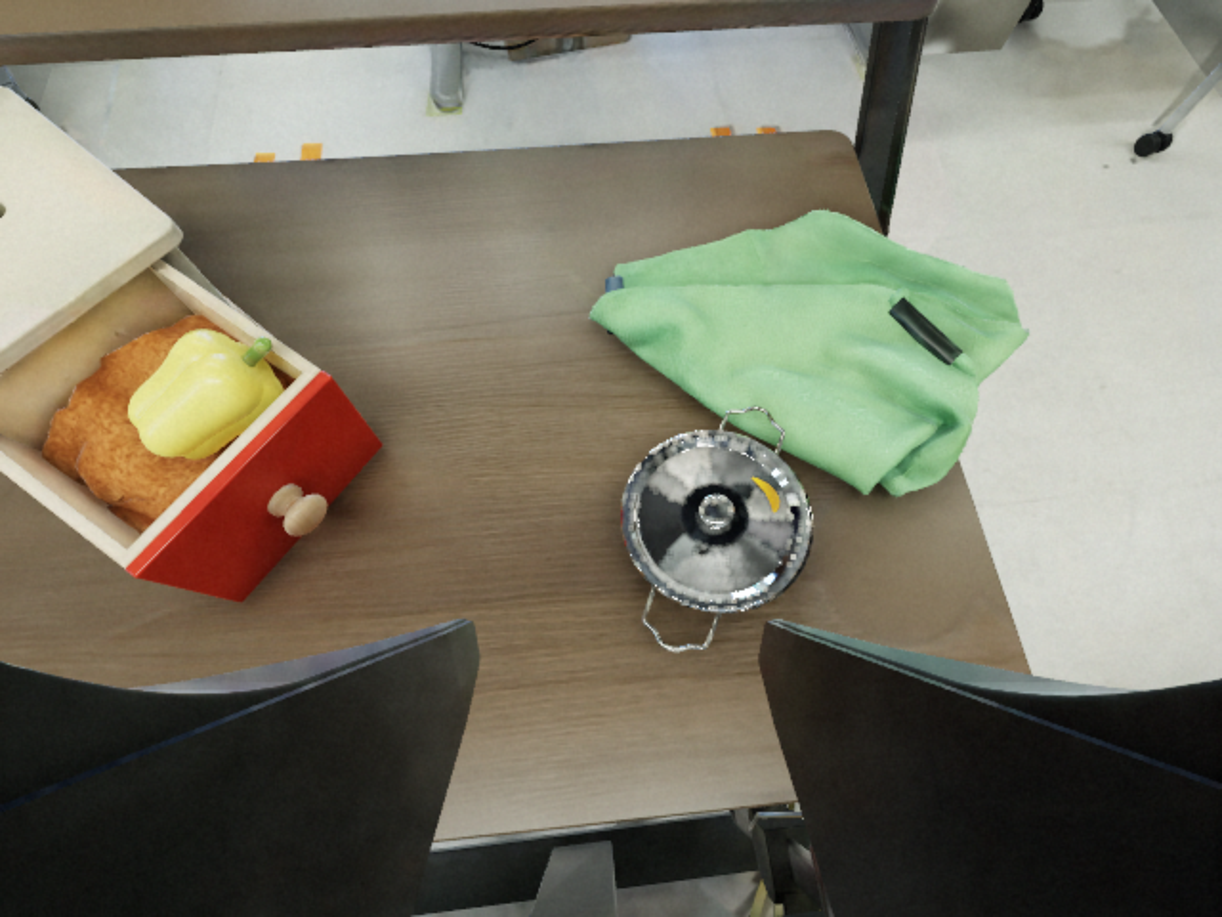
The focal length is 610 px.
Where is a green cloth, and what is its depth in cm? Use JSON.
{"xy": [734, 318], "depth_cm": 38.7}
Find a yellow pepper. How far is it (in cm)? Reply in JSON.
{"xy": [193, 419], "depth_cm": 27.0}
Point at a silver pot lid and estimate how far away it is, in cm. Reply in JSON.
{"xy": [711, 520], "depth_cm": 30.6}
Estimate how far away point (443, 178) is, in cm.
45.2
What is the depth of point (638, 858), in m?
0.84
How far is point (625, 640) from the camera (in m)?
0.33
